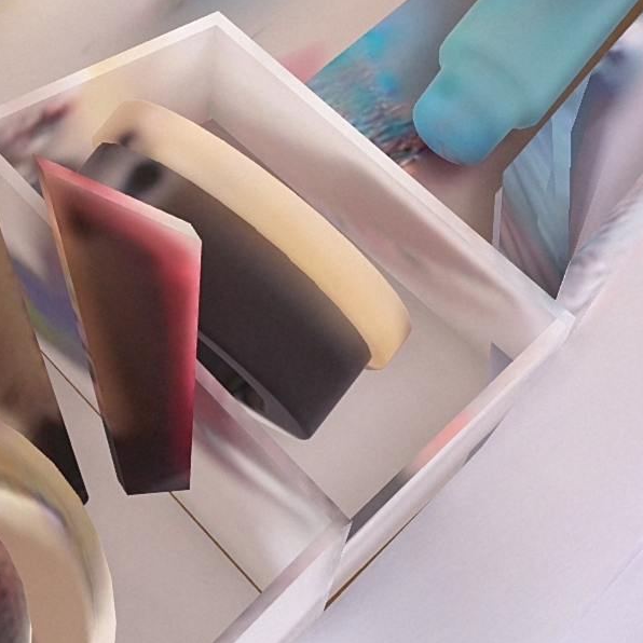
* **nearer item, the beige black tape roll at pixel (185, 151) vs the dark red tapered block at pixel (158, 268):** The dark red tapered block
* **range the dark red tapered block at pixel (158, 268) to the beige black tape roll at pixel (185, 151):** 7 cm
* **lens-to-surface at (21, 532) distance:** 48 cm
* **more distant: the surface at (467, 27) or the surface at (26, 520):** The surface at (467, 27)
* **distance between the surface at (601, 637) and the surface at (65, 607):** 12 cm
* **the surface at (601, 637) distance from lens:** 49 cm
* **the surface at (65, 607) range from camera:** 48 cm
